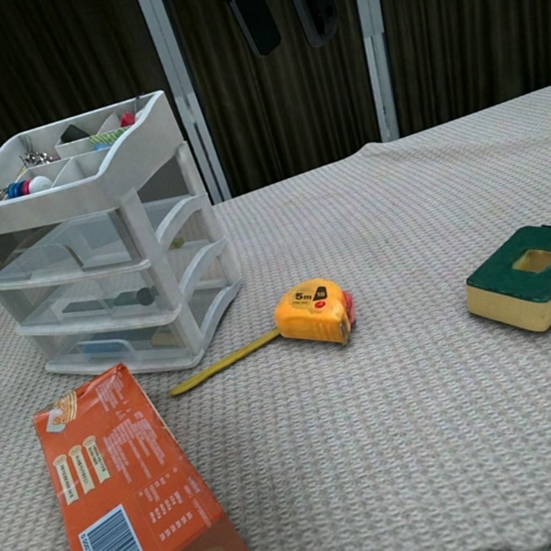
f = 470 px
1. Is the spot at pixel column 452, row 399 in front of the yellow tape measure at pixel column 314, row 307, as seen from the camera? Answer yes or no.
yes
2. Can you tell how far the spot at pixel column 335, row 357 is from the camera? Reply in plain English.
Its depth is about 428 mm.
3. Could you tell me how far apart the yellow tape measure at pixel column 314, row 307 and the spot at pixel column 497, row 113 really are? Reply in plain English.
Just about 625 mm.
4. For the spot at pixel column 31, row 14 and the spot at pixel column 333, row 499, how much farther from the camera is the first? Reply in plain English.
I'd say 663 mm.
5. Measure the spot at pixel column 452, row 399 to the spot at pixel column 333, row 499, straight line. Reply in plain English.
Roughly 116 mm in a straight line.
